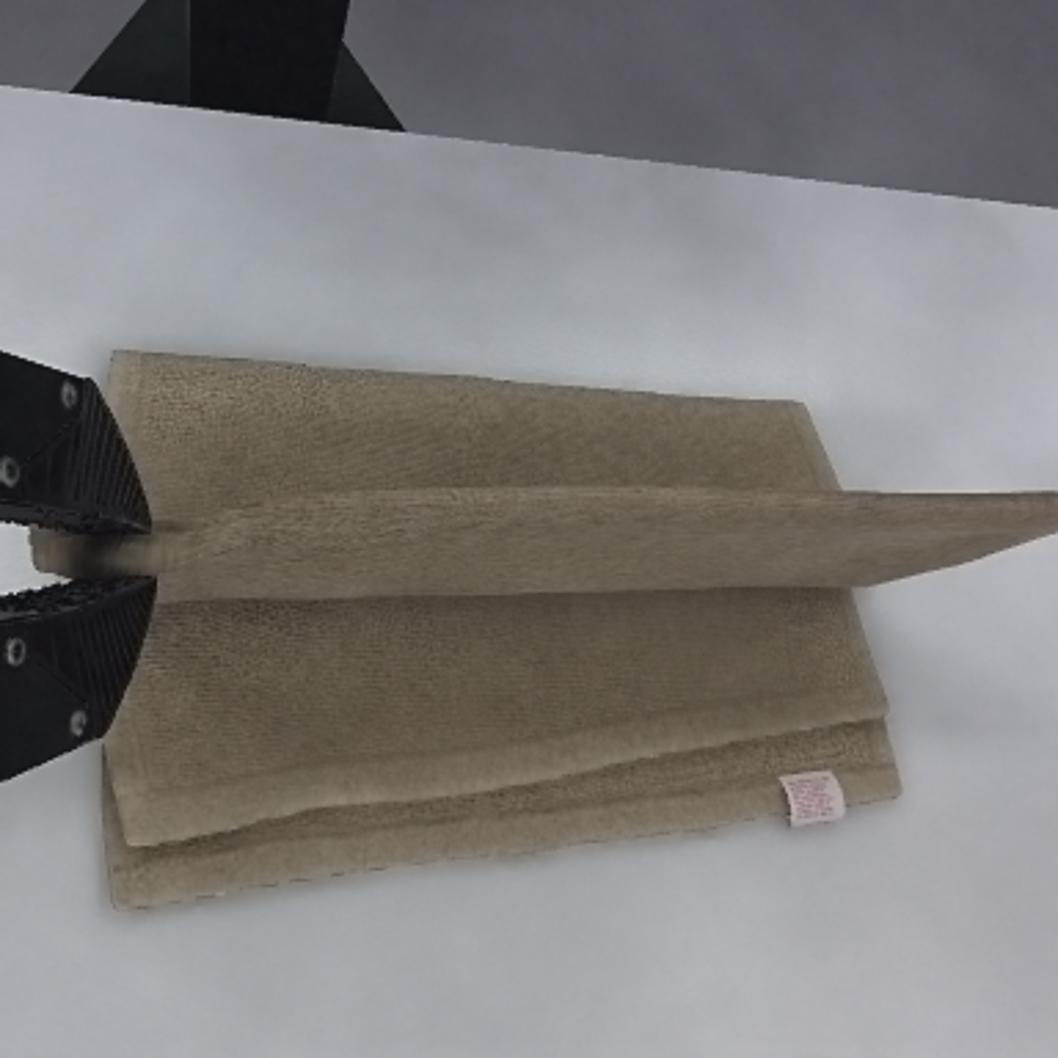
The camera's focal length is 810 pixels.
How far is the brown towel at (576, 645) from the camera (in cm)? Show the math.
True span ≈ 19.4 cm
Endpoints: (544, 383), (601, 839)
Span in pixels = √((601 − 544)² + (839 − 383)²) = 460 px
Depth = focal length × true span ÷ span in pixels = 810 × 19.4 ÷ 460 = 34.2 cm
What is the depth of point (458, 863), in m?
0.298
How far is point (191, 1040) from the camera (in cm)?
25.8
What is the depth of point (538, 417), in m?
0.360
